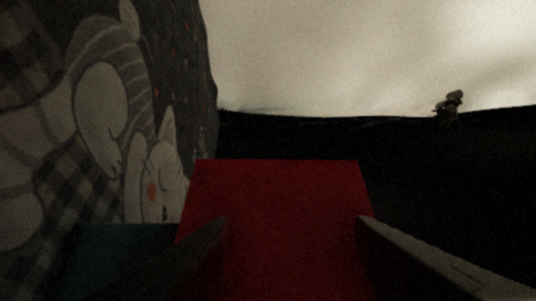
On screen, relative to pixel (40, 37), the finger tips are lower.
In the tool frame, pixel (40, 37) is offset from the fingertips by 114 millimeters left, 77 millimeters up and 38 millimeters forward.
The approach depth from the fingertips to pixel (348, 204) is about 34 millimeters.
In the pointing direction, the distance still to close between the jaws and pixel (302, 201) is 36 millimeters.
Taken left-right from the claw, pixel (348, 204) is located 33 millimeters right.
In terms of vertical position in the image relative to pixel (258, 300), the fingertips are further up.
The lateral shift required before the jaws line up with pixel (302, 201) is 9 millimeters right.
